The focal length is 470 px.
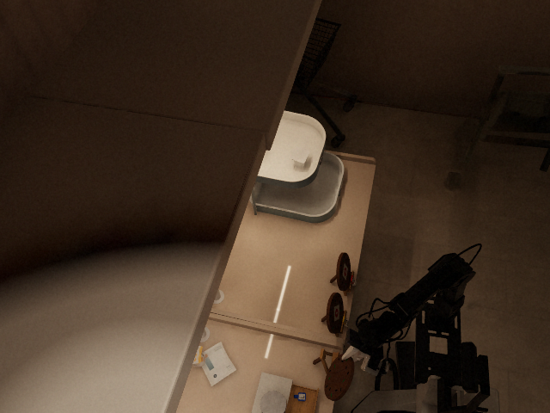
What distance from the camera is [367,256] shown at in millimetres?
2795

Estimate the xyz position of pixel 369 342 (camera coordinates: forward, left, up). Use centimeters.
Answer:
(119.7, -24.3, -34.6)

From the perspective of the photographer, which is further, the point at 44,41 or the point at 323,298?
the point at 323,298

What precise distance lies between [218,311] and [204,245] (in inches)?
40.83

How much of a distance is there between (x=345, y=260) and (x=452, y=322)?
0.42m

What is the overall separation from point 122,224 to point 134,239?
0.04 metres

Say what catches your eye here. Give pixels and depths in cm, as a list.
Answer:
- white flat packet (213, 369): 157.7 cm
- small white cup (301, 157): 175.9 cm
- grey round disc (279, 406): 136.7 cm
- round brown disc (336, 314): 157.9 cm

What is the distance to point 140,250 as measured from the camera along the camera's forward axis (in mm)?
696

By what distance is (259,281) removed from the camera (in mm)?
1770

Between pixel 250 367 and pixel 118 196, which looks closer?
pixel 118 196

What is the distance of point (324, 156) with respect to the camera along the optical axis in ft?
6.75

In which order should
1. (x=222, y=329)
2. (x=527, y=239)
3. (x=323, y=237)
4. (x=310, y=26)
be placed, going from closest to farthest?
(x=310, y=26), (x=222, y=329), (x=323, y=237), (x=527, y=239)

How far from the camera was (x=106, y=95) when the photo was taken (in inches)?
35.35

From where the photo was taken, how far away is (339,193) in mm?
1942

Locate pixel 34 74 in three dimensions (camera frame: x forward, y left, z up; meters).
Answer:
(0.922, 0.473, 0.260)

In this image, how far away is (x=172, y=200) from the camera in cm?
74.7

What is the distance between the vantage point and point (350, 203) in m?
1.95

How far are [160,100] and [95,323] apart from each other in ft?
1.44
